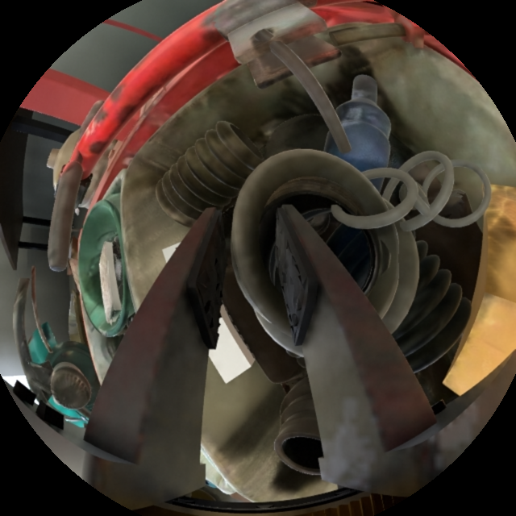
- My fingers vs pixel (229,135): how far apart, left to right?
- left: 0.019 meters
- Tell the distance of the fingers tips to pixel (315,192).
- 0.049 meters
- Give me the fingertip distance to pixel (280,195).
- 0.032 meters
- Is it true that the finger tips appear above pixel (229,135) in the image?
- no
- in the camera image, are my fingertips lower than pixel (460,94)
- yes
